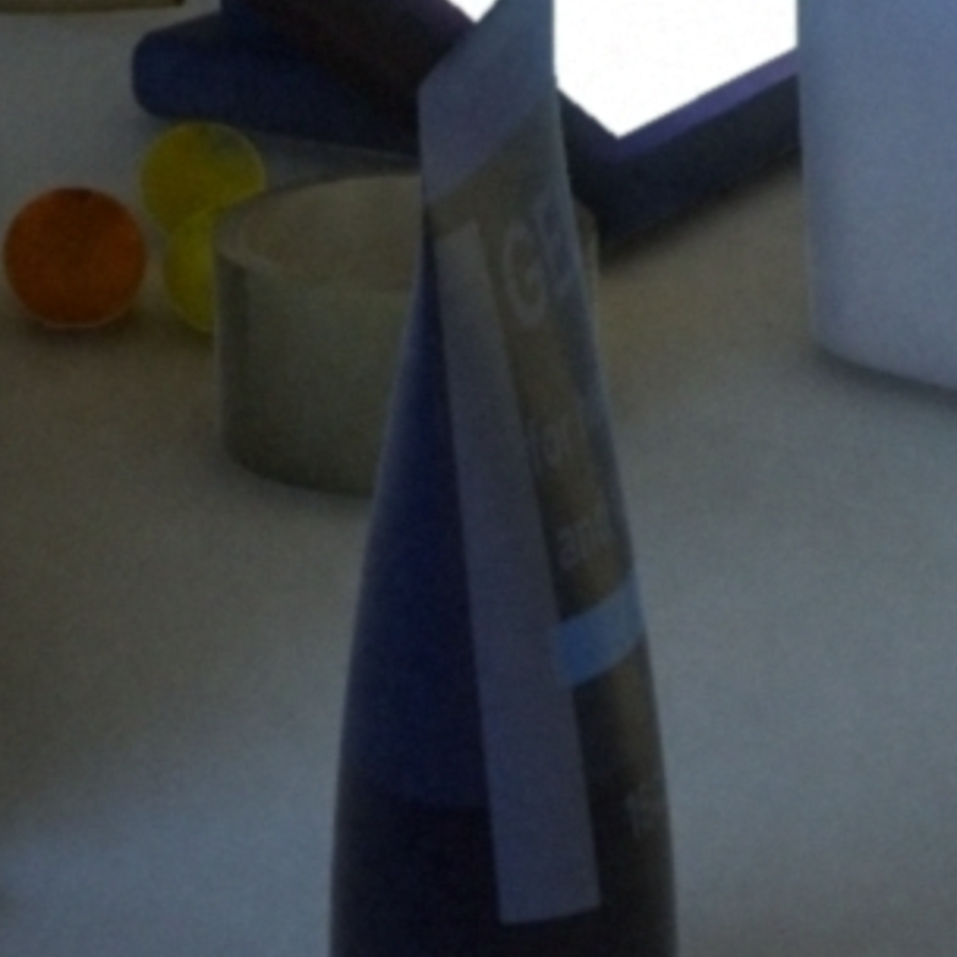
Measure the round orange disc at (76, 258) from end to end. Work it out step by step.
Physical span ≈ 3.5 cm
Endpoints: (3, 258), (147, 258)
Span in pixels = 147 - 3 = 144 px
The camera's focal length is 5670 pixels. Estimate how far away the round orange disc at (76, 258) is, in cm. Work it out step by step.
Depth = focal length × physical span / span in pixels = 5670 × 3.5 / 144 = 137.8 cm
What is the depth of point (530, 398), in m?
0.93
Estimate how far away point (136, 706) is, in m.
1.18
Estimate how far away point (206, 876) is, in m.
1.10
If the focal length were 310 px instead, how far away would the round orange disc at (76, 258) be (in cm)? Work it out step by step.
Depth = focal length × physical span / span in pixels = 310 × 3.5 / 144 = 7.5 cm
